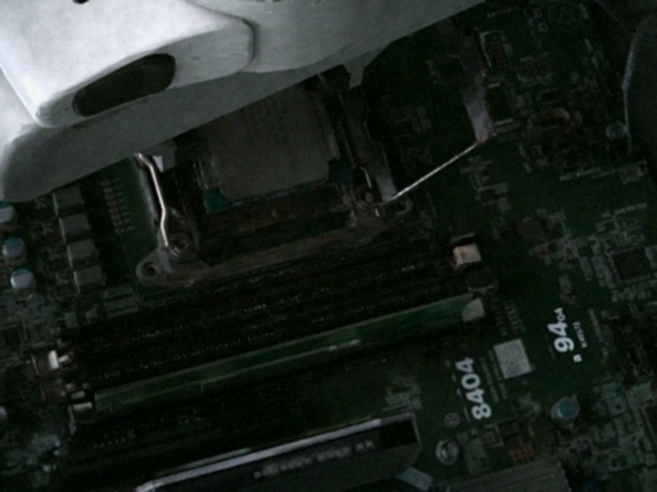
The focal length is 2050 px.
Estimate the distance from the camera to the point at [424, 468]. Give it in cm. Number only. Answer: 71.8
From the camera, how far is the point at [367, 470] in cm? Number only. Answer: 67.3
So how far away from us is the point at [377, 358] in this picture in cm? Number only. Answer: 73.0
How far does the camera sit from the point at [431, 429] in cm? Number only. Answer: 72.3
